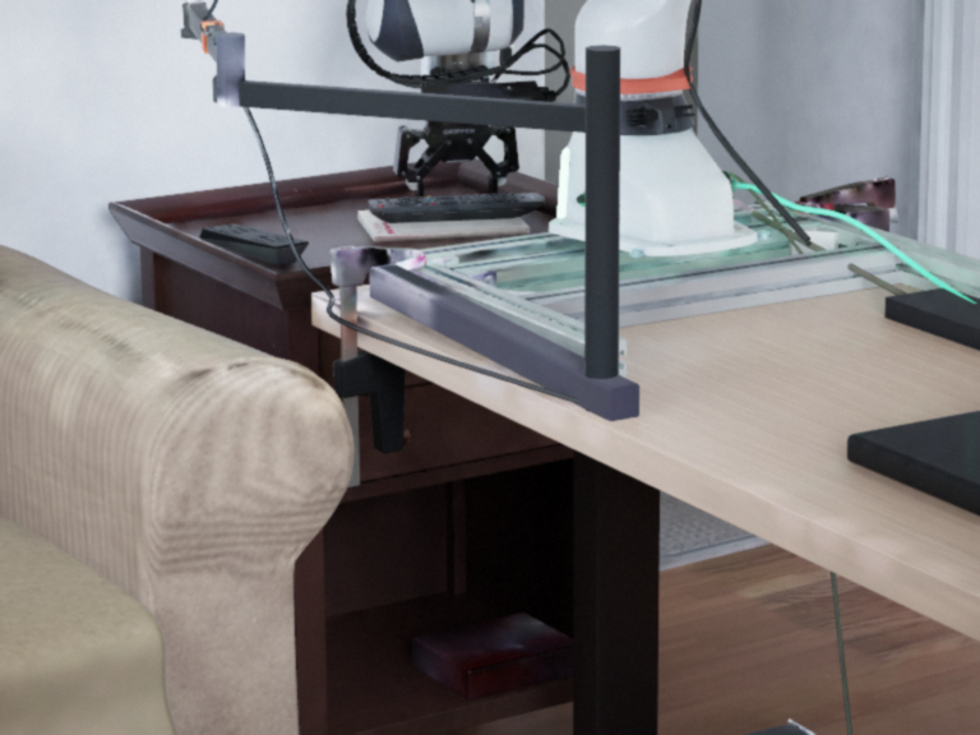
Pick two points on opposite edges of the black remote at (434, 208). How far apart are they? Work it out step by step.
Physical size ≈ 20.8 cm
Endpoints: (370, 211), (543, 204)
Apparent size = √((543 − 370)² + (211 − 204)²) = 173 px
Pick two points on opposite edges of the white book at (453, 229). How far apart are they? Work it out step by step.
Physical size ≈ 19.7 cm
Endpoints: (363, 226), (529, 233)
Apparent size = √((529 − 363)² + (233 − 226)²) = 166 px
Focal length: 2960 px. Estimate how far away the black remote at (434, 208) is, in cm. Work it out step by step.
Depth = focal length × physical size / apparent size = 2960 × 20.8 / 173 = 355.9 cm
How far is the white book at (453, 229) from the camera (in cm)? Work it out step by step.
Depth = focal length × physical size / apparent size = 2960 × 19.7 / 166 = 351.3 cm
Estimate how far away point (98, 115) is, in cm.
364.0
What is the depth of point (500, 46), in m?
3.437
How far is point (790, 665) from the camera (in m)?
3.941
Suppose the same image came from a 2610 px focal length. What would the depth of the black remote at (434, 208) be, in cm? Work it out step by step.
Depth = focal length × physical size / apparent size = 2610 × 20.8 / 173 = 313.8 cm
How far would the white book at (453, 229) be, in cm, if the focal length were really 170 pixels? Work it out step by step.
Depth = focal length × physical size / apparent size = 170 × 19.7 / 166 = 20.2 cm
